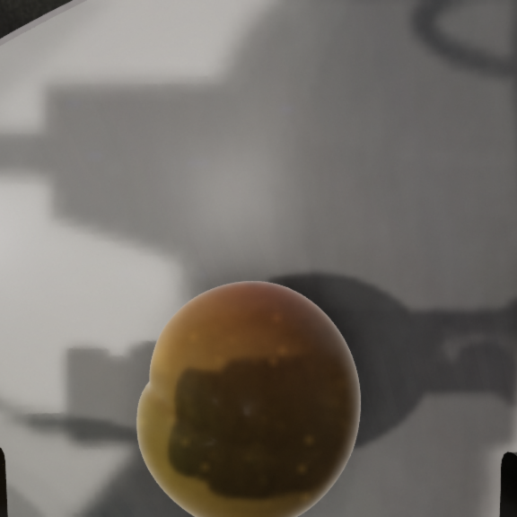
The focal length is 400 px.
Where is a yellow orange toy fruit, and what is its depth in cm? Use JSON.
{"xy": [241, 436], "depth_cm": 8.2}
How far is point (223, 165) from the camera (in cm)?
13.1
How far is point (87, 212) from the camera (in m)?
0.132
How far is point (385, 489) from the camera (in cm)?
14.0
